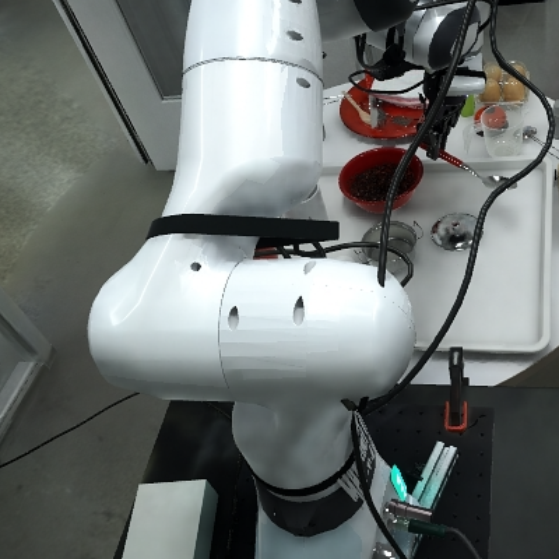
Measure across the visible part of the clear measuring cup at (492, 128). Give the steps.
Physical span ≈ 10.7 cm
Edges: (465, 126), (522, 132)
Apparent span = sqrt((522 - 465)^2 + (132 - 126)^2) = 57 px
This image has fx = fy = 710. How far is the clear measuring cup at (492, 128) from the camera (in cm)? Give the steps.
Depth = focal length * physical span / apparent span = 710 * 10.7 / 57 = 133.3 cm
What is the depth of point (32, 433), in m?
2.118
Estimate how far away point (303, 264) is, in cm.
51.3
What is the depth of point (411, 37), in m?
0.966
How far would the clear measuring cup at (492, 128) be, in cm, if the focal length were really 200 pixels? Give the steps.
Depth = focal length * physical span / apparent span = 200 * 10.7 / 57 = 37.5 cm
